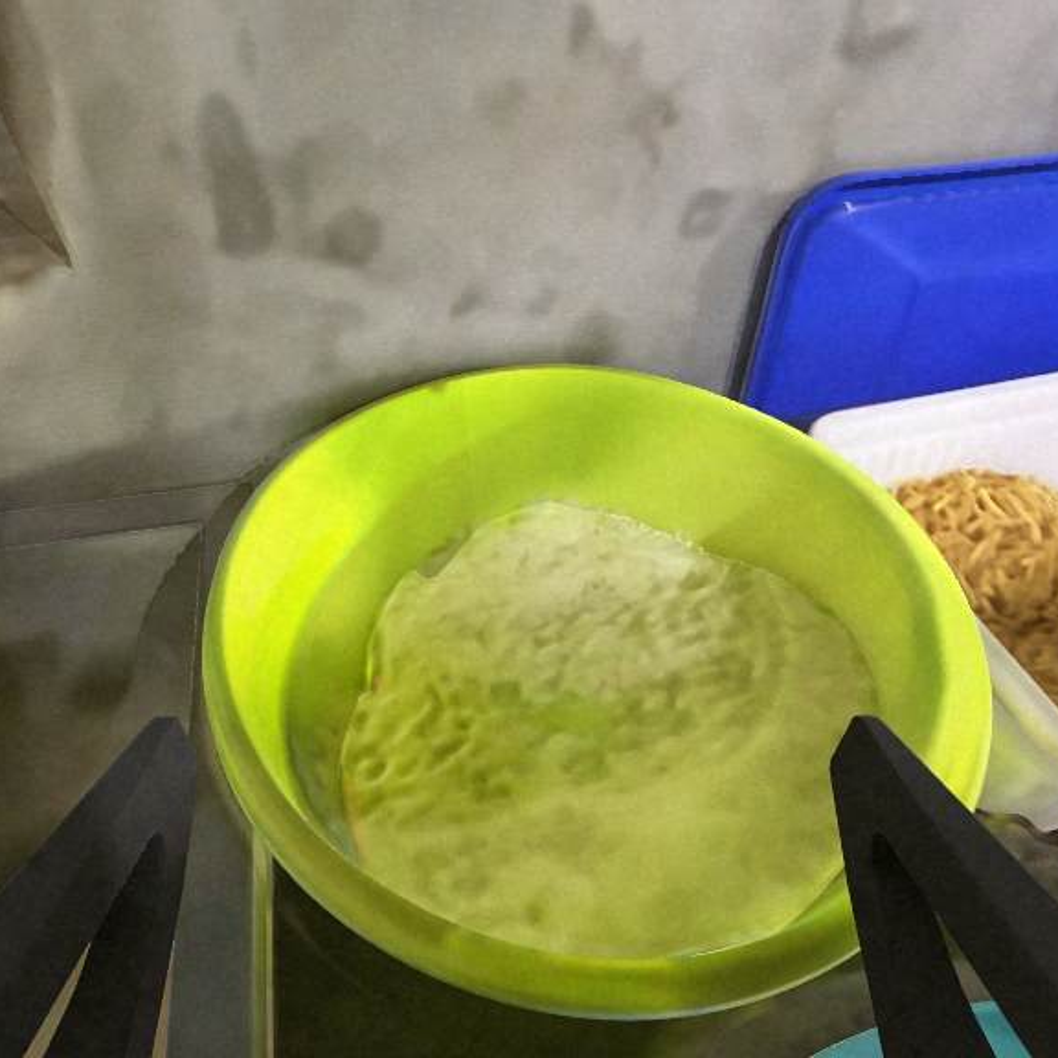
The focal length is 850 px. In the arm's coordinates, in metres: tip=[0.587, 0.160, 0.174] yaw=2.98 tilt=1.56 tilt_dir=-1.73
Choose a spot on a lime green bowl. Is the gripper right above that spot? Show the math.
Lime green bowl: at (825, 529)
Spot straight below the gripper: (505, 960)
Offset right in the picture ≈ 0.127 m
Offset up in the picture ≈ 0.168 m
Picture right, in the arm's axes = (cos(yaw), sin(yaw)) = (cos(2.98), sin(2.98)) = (-0.987, 0.161)
Picture up, in the arm's axes = (-sin(yaw), cos(yaw)) = (-0.161, -0.987)
Move = offset right · picture right + offset up · picture up = 0.127 · (-0.987, 0.161) + 0.168 · (-0.161, -0.987) = (-0.152, -0.145) m
New position = tip + move = (0.587, 0.160) + (-0.152, -0.145) = (0.435, 0.015) m
Length of the move = √((-0.152)² + (-0.145)²) = 0.210 m
Lined up (within 0.02 m)? 0.210 ≥ 0.02, so no
